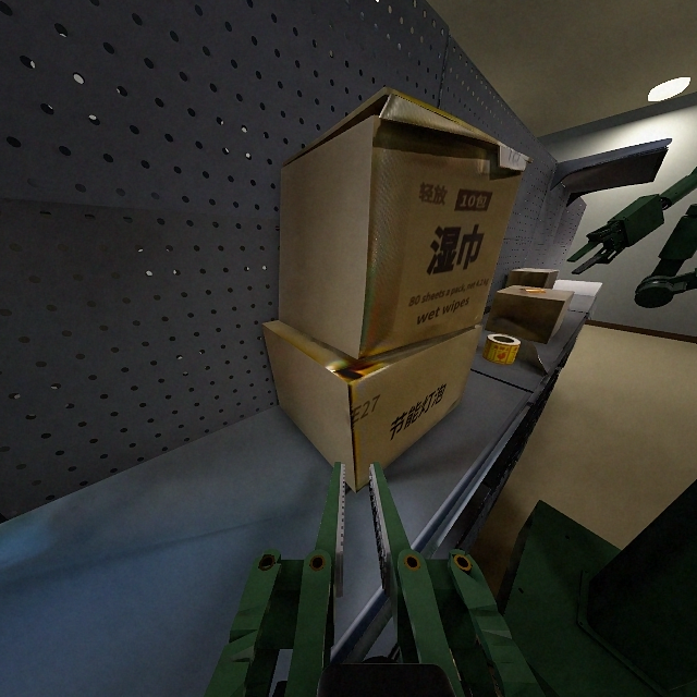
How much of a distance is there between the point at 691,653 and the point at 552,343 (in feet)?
2.360

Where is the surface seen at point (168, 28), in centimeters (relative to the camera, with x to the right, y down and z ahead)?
(-15.9, -28.3, 18.9)

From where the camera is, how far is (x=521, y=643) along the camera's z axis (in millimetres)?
591

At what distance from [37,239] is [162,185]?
10.9 cm

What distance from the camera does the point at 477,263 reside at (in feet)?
0.818

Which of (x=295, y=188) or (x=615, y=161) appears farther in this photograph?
(x=615, y=161)

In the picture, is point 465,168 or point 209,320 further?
point 209,320

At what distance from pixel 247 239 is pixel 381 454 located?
313mm

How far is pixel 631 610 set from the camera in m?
0.528

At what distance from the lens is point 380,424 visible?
0.225 metres

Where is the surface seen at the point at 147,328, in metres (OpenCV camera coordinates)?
(-0.228, -0.023, 0.243)

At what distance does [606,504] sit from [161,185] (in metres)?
2.178

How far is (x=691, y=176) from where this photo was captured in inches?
22.46

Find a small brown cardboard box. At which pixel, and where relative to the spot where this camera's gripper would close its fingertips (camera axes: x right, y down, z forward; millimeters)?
(522, 317), offset (519, -191, 489)

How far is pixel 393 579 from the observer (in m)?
0.088

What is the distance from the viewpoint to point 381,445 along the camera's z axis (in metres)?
0.238

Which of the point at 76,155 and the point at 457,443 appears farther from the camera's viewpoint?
the point at 457,443

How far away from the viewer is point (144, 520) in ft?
0.700
